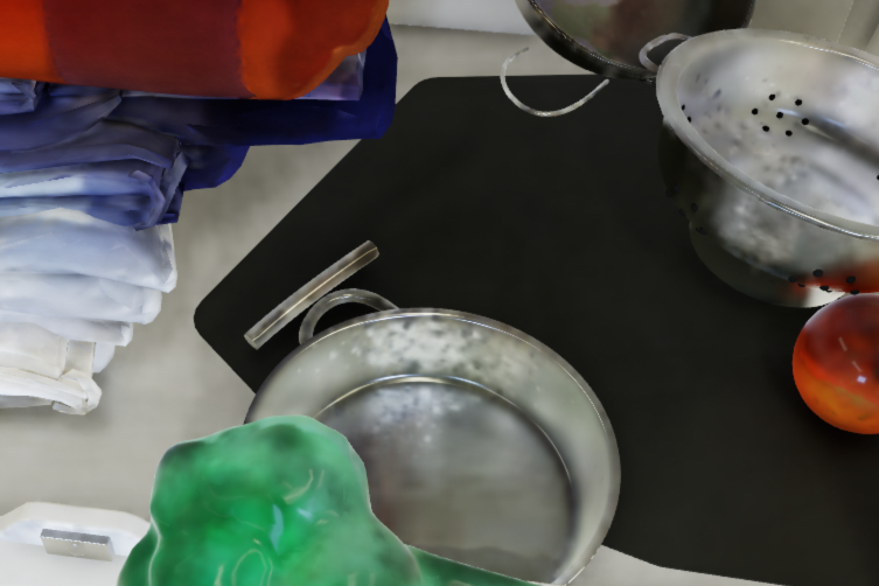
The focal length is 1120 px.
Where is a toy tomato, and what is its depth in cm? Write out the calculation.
Pixel: (845, 367)
Edge pixels: (869, 294), (869, 433)
Apparent size = 433 - 294 = 139 px
Physical size ~ 3.7 cm
Distance = focal length * physical size / apparent size = 1120 * 3.7 / 139 = 29.8 cm
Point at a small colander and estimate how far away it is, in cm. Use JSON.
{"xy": [877, 190], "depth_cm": 34.4}
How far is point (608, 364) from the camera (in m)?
0.33
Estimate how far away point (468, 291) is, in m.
0.35
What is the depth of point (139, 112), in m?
0.26
